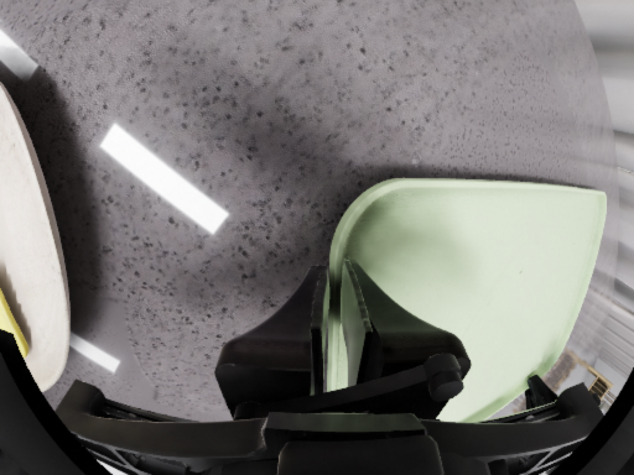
Camera-to-spot at pixel x=476, y=266 range? Use a full sentence. -> The spot at pixel x=476, y=266 is at a depth of 0.167m.
Of the spot at pixel x=60, y=423 and the spot at pixel x=227, y=379, which one is farther from the camera? Use a full sentence. -> Comparing the spot at pixel x=60, y=423 and the spot at pixel x=227, y=379, the more distant object is the spot at pixel x=227, y=379.
At what distance from the camera does the spot at pixel x=377, y=224 appear? Use a full sentence. -> From the lens, the spot at pixel x=377, y=224 is about 0.133m away.
i need the depth for the spot at pixel x=524, y=351
Use a full sentence. -> Along the camera's viewing axis, the spot at pixel x=524, y=351 is 0.248m out.
